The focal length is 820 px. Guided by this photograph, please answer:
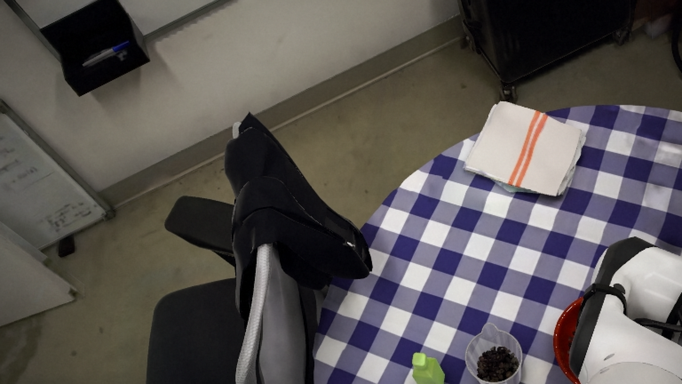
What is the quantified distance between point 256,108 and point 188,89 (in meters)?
0.240

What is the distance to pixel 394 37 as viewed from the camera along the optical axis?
2497 mm

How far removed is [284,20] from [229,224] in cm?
83.9

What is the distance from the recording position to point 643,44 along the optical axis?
2378 millimetres

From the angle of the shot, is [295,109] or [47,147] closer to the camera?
[47,147]

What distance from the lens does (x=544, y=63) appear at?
2.348m

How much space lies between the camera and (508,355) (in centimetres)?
125.3

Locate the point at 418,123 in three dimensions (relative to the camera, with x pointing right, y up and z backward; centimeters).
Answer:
(23.6, 20.9, -247.6)

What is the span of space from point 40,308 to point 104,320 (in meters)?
0.218

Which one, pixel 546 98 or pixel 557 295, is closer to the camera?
pixel 557 295

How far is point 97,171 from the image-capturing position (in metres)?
2.502

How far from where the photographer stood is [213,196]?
2.569 meters

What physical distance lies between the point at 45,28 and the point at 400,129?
1047 millimetres

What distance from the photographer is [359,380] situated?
132.9cm

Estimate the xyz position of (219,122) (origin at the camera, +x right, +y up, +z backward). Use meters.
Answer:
(-0.375, 0.215, -2.520)

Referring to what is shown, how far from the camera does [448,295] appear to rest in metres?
1.360

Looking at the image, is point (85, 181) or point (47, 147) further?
point (85, 181)
